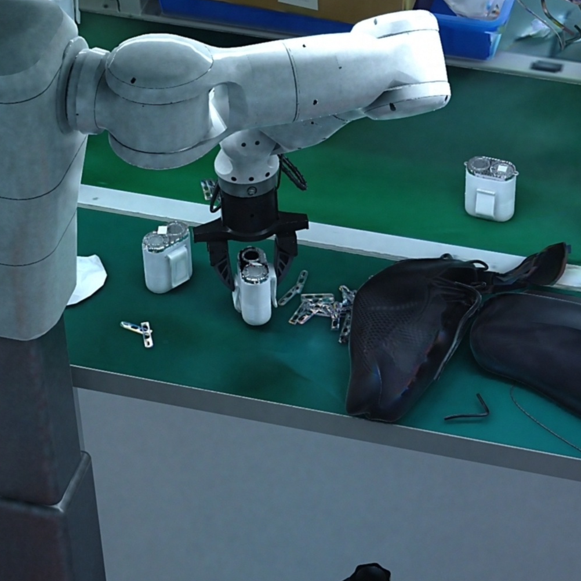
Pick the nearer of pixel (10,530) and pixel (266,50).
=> pixel (266,50)
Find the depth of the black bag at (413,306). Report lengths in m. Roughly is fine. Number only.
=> 3.0
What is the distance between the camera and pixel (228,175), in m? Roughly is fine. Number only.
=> 2.9
